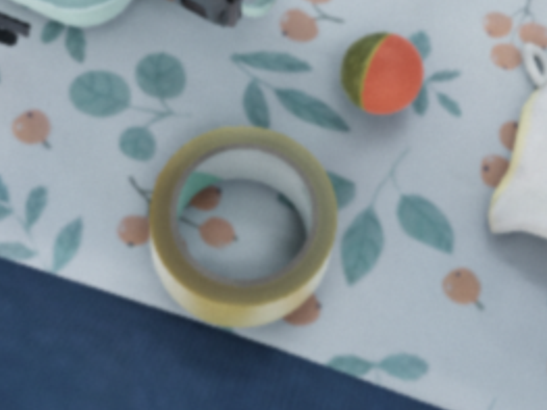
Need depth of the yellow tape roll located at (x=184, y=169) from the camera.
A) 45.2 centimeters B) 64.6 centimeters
B
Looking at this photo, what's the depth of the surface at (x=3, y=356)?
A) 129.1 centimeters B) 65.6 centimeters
B
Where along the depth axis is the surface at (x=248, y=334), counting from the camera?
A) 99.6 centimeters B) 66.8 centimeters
B
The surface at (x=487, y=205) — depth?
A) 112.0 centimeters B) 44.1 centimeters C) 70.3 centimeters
C
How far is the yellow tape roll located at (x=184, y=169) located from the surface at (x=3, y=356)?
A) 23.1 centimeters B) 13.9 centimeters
B
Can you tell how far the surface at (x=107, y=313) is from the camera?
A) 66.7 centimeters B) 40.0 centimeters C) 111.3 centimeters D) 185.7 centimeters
A
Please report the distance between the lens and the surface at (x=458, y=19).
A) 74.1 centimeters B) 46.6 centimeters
A
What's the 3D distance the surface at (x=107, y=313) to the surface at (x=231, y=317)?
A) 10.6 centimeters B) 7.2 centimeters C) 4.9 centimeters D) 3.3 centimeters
B
